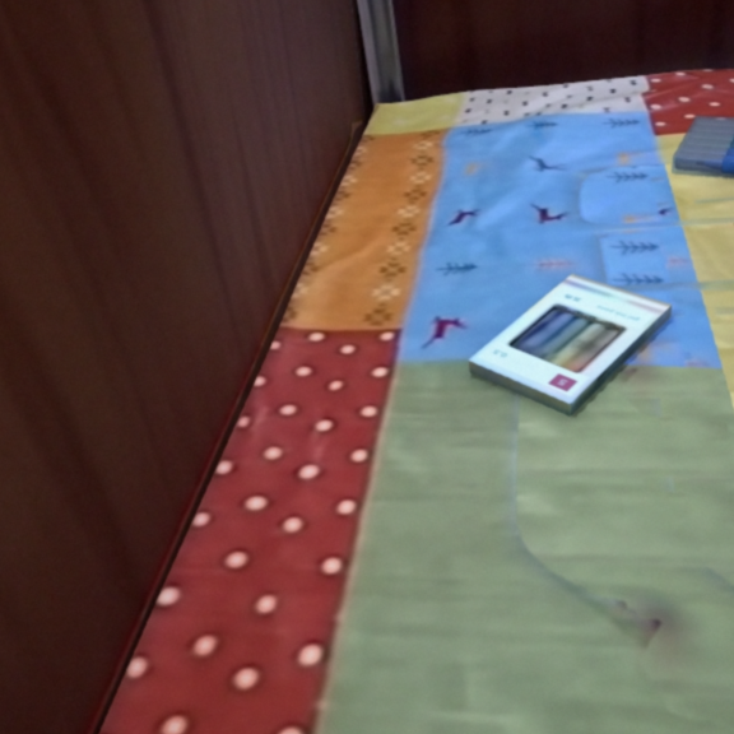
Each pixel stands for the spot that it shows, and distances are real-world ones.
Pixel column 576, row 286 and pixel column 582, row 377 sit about 10.3 centimeters from each other.
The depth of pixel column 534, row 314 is 54.1 centimeters.
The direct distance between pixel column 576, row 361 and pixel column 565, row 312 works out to 5.4 centimeters.
